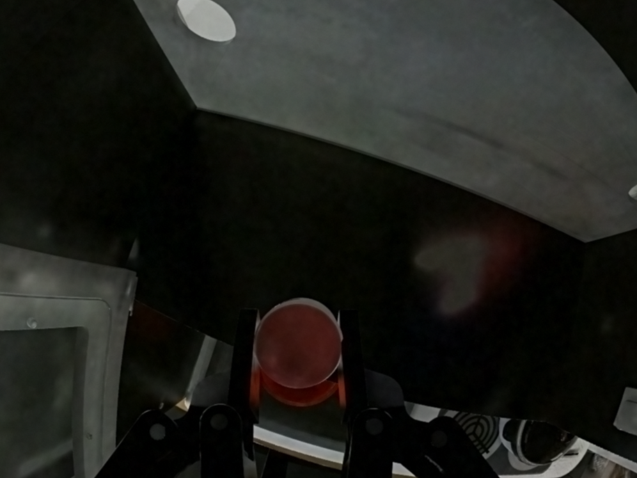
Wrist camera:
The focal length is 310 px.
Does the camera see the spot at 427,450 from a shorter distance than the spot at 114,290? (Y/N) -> Y
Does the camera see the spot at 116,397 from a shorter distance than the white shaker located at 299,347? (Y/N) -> N
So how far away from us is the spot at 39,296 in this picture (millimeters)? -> 82 millimetres
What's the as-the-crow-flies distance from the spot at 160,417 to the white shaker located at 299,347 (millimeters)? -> 47 millimetres
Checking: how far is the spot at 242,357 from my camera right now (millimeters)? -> 93 millimetres
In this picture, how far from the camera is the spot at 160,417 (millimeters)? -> 72 millimetres
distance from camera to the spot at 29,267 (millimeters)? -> 78 millimetres
